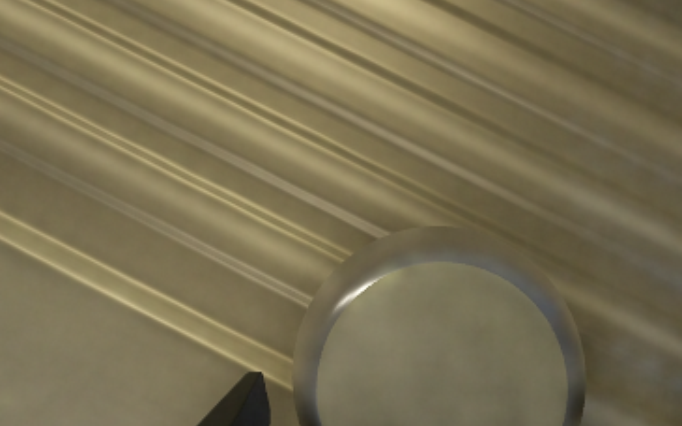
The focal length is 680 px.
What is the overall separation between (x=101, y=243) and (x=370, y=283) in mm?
90

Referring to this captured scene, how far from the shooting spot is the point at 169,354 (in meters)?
0.168

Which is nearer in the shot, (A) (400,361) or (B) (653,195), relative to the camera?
(A) (400,361)

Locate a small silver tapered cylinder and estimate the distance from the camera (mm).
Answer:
(460, 326), 111 mm

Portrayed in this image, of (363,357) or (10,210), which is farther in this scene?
(10,210)

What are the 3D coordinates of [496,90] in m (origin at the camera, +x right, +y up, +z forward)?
(0.040, 0.031, 0.171)

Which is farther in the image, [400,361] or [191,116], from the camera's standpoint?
[191,116]

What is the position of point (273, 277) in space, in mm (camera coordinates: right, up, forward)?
(-16, -16, 170)

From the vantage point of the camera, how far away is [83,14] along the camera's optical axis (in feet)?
0.611

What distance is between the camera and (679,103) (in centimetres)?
16.5

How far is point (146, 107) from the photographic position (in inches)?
7.07

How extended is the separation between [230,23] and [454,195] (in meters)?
0.072

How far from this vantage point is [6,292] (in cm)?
17.4

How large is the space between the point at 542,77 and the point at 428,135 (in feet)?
0.107

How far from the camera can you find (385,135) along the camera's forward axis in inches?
6.78

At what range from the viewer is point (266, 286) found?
0.171 m

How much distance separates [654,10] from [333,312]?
0.396 ft

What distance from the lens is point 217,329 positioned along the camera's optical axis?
0.558ft
